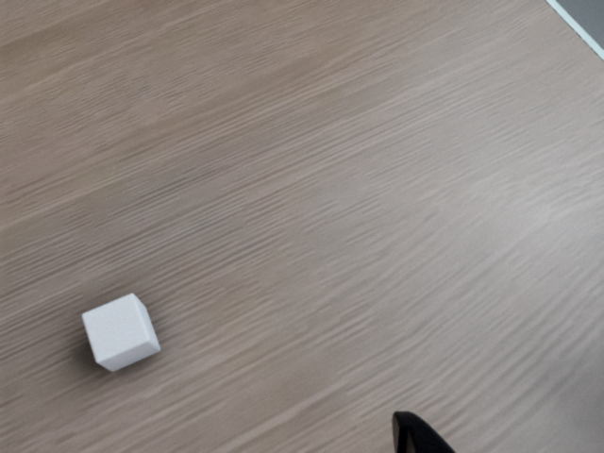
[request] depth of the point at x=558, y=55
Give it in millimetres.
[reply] The camera is 283 mm from the point at x=558, y=55.
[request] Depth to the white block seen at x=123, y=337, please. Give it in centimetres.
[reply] The white block seen at x=123, y=337 sits about 20.5 cm away.
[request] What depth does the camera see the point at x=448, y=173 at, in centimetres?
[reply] The depth is 25.5 cm.
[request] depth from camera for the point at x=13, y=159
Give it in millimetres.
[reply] Its depth is about 257 mm.
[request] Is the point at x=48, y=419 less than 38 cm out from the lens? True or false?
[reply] True
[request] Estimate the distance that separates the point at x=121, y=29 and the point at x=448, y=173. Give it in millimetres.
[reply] Approximately 176 mm.
